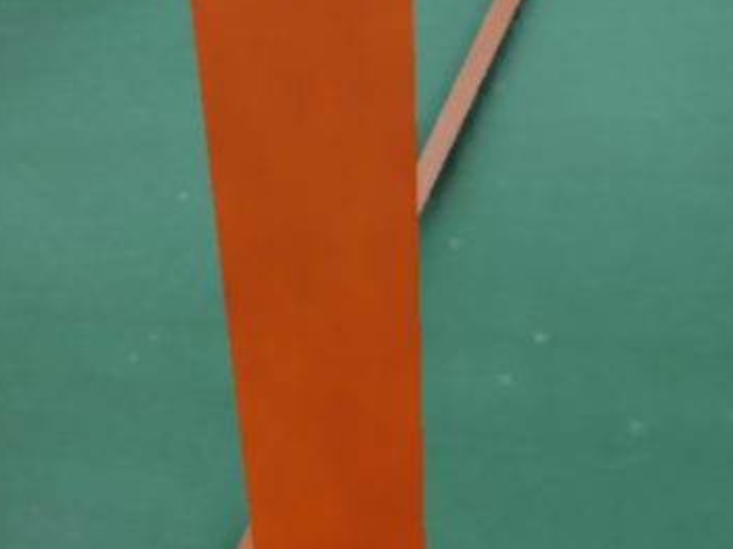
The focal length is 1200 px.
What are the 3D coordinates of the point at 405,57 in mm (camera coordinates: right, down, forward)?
(2, -10, 55)

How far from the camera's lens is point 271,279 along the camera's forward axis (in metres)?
0.061

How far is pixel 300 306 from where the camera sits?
0.061m

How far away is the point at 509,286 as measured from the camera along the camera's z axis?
45.6 cm

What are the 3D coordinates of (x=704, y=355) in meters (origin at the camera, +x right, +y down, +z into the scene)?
(0.115, 0.028, 0.418)

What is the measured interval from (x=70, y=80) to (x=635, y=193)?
0.284 m

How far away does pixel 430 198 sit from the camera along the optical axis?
18.80 inches

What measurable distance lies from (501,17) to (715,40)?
8.0cm

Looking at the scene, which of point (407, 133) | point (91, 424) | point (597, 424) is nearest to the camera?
point (407, 133)

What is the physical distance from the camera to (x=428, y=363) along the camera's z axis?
466 mm

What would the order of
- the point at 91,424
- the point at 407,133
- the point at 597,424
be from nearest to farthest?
1. the point at 407,133
2. the point at 597,424
3. the point at 91,424

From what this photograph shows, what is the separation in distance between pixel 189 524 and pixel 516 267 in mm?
178

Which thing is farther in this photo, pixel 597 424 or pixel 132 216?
pixel 132 216

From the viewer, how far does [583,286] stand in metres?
0.442

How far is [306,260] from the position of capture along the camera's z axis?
60 mm

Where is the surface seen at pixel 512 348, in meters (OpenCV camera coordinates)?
(0.054, 0.028, 0.451)

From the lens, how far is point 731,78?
430mm

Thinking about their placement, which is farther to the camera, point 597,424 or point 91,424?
point 91,424

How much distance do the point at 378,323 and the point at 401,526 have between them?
13 mm

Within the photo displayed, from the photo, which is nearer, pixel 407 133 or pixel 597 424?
pixel 407 133

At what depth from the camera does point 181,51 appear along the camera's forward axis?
0.549 m

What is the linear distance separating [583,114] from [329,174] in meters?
0.408
